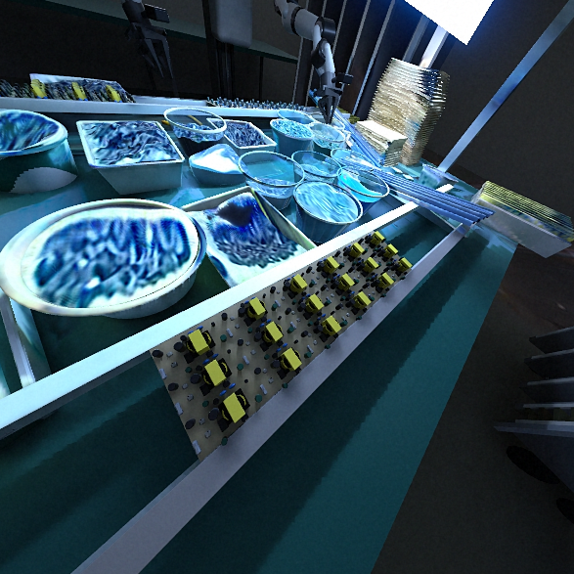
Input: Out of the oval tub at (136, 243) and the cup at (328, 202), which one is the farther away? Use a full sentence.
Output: Comparing the cup at (328, 202) and the oval tub at (136, 243), the more distant object is the cup.
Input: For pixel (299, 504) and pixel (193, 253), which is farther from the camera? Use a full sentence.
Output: Comparing pixel (299, 504) with pixel (193, 253), the object at greater depth is pixel (193, 253).
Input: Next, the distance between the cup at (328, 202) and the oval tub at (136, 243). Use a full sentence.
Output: The vector from the cup at (328, 202) to the oval tub at (136, 243) has a length of 34.9 cm.
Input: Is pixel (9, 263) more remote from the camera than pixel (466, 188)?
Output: no
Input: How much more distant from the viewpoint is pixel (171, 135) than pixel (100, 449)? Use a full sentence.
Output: Along the viewing axis, pixel (171, 135) lies beyond pixel (100, 449) by 37.1 cm.
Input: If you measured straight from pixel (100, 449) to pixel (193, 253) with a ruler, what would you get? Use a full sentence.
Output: The Euclidean distance from pixel (100, 449) to pixel (193, 253) measures 22.7 cm.
